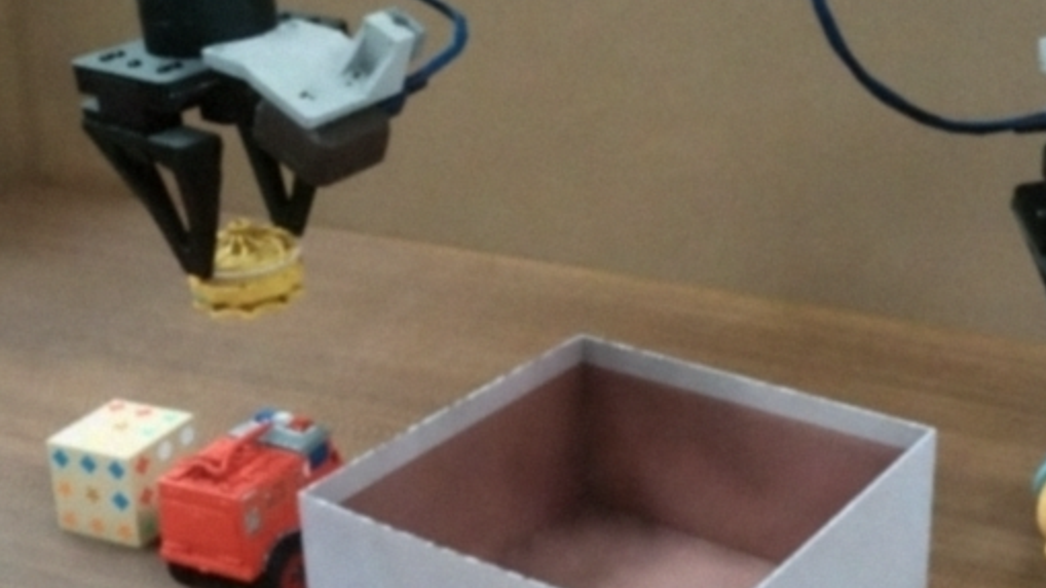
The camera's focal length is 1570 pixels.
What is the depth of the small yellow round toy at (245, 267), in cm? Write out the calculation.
Physical size ≈ 4.5 cm
Edge pixels: (241, 220), (251, 318)
Size in the image = sqrt((251 - 241)^2 + (318 - 220)^2) = 99 px
Depth = focal length * physical size / size in the image = 1570 * 4.5 / 99 = 71.4 cm
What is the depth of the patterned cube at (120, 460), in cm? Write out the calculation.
Physical size ≈ 6.9 cm
Edge pixels: (104, 540), (132, 403)
Size in the image = sqrt((132 - 104)^2 + (540 - 403)^2) = 140 px
Depth = focal length * physical size / size in the image = 1570 * 6.9 / 140 = 77.4 cm
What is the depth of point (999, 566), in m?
0.738
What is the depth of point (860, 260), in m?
1.021
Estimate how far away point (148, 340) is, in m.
0.996
